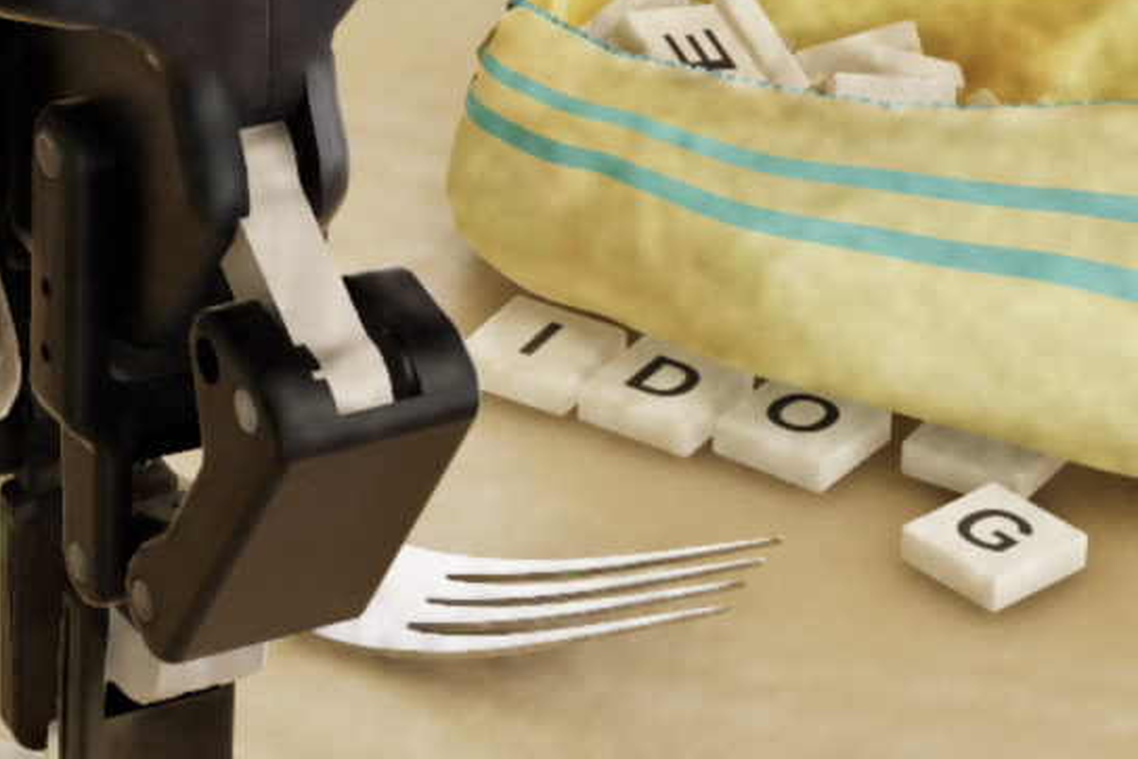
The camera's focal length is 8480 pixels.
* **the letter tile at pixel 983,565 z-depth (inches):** 47
